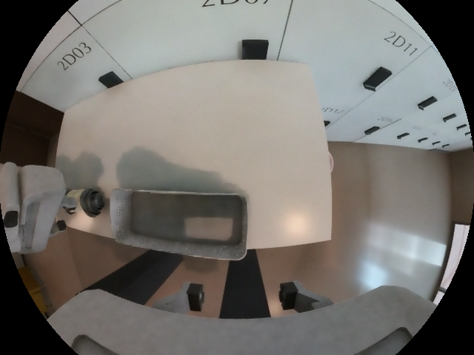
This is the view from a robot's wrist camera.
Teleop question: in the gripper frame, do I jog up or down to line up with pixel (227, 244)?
down
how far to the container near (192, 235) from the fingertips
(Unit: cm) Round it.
roughly 19 cm
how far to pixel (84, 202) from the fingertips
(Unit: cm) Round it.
roughly 36 cm
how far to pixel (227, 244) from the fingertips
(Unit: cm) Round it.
roughly 17 cm
